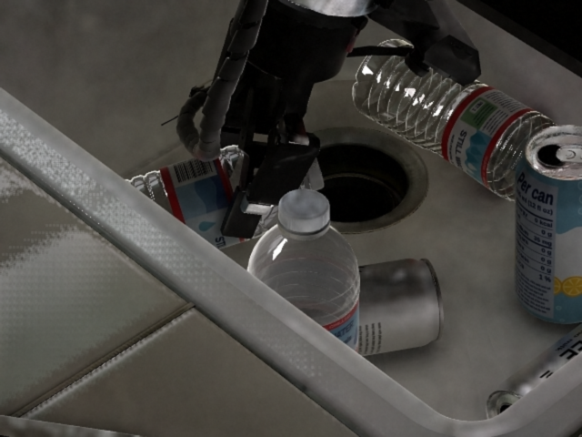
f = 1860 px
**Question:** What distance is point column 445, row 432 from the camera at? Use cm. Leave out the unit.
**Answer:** 81.8

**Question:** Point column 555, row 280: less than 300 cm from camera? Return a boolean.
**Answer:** true

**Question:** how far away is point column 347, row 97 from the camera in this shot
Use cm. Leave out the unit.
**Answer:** 140.3

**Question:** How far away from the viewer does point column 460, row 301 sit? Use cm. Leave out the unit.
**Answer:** 124.1

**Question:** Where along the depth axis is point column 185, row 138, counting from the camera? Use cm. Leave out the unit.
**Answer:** 115.9

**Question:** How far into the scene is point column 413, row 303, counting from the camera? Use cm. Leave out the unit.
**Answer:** 117.0

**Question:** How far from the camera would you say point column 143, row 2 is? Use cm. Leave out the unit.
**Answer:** 127.9

